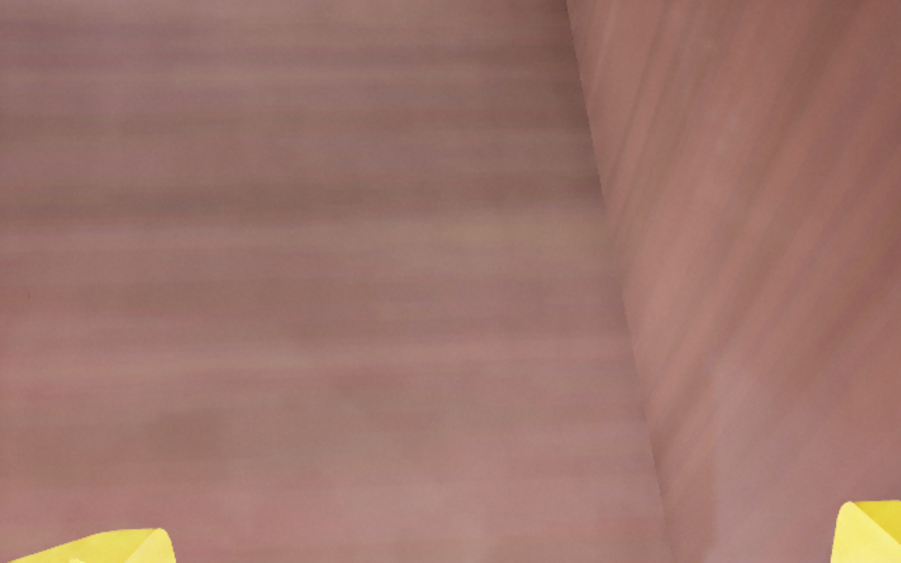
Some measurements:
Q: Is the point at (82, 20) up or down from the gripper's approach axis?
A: Down.
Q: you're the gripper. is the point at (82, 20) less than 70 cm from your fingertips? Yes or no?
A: yes
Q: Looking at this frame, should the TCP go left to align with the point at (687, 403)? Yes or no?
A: no
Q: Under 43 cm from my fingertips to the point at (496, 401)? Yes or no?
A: yes
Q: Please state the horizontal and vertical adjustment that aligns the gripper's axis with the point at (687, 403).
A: Right: 5.3 cm; down: 8.1 cm.
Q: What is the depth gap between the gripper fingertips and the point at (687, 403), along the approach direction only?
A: Approx. 13.4 cm.
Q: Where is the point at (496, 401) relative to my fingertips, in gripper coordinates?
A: Right: 0.8 cm; down: 10.2 cm; forward: 16.3 cm.
